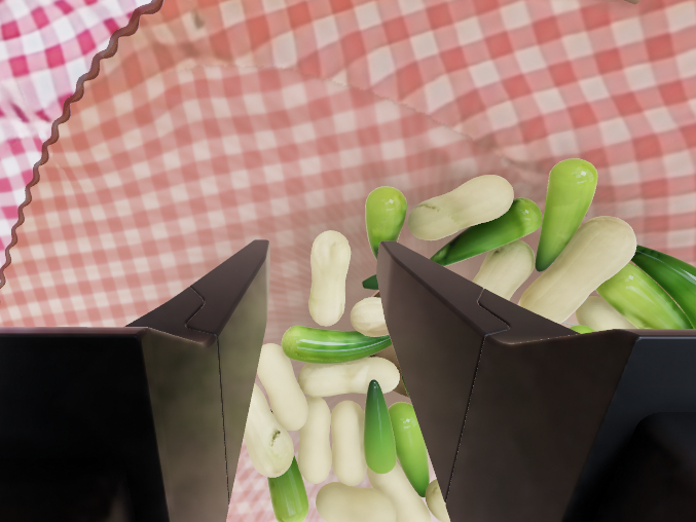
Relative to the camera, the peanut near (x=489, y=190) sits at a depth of 13.7 cm.
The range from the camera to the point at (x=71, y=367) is 3.6 cm.
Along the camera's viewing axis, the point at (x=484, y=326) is 6.7 cm out.
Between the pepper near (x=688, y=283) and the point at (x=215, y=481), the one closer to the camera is the point at (x=215, y=481).
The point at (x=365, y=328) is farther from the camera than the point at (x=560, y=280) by 2.2 cm.
